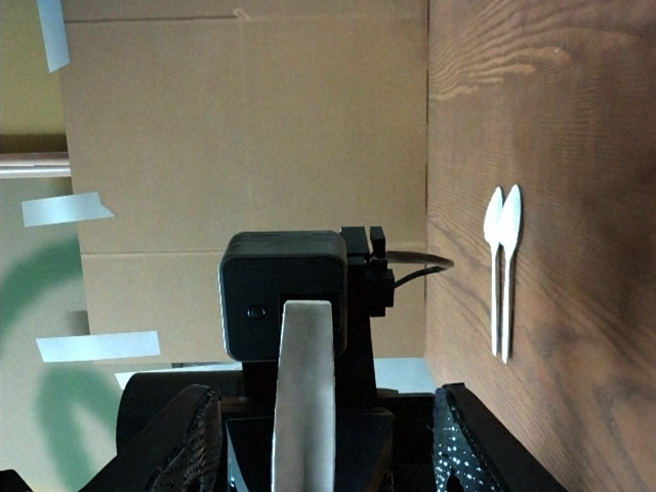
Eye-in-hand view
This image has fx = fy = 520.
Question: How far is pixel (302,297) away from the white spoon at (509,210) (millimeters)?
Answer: Approximately 320 millimeters

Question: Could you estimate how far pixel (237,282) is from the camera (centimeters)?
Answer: Approximately 17.1 centimeters

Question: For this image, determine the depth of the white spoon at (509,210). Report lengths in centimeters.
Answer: Approximately 46.4 centimeters

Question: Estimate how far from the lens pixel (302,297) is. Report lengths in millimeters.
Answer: Approximately 199 millimeters

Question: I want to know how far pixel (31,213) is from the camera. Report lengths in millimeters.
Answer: Approximately 902 millimeters

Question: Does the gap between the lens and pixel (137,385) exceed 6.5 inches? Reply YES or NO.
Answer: YES

